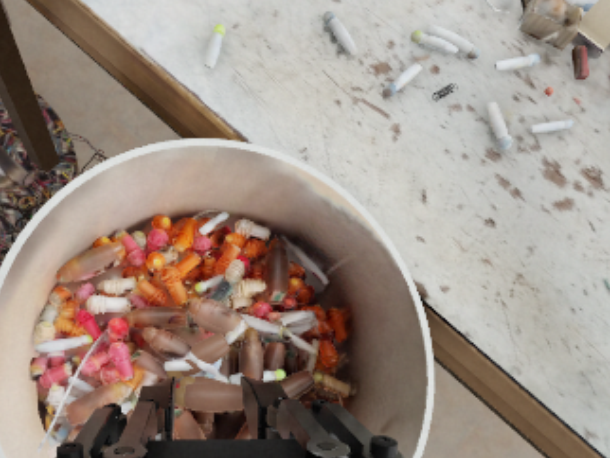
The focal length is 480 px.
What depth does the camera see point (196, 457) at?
11.7 cm
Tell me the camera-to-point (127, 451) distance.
10.3 cm
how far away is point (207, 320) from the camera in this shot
23.6 cm
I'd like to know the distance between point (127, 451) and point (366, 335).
17.1 cm
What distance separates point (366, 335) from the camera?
25.8 cm
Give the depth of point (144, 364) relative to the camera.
22.5 cm
